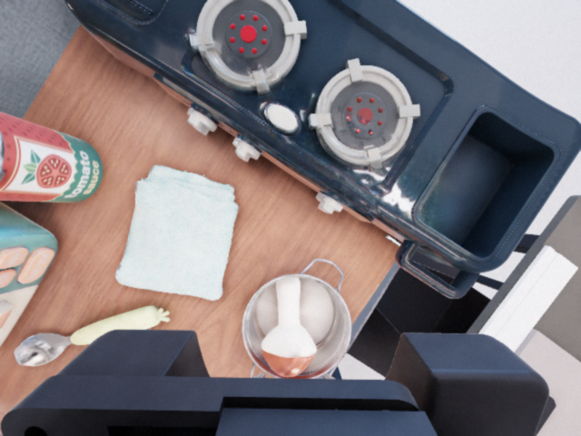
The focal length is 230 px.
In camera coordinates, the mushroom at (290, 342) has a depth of 19 cm.
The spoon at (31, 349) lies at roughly 23 cm from the camera.
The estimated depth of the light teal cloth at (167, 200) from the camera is 22 cm.
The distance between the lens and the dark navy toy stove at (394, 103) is 19 cm.
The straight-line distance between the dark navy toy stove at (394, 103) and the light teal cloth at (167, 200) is 22 cm.
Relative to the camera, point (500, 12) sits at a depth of 93 cm.
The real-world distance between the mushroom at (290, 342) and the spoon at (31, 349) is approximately 26 cm.
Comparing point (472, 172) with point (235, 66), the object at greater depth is point (472, 172).
